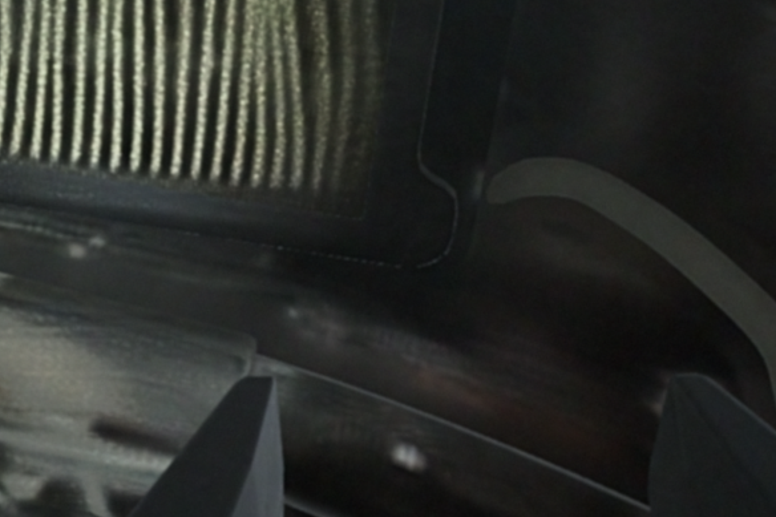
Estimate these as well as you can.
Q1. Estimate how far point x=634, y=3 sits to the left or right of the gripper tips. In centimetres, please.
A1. Taken left-right from the claw, point x=634, y=3 is located 4.9 cm to the right.

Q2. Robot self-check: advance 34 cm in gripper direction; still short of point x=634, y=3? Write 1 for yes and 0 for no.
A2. 0

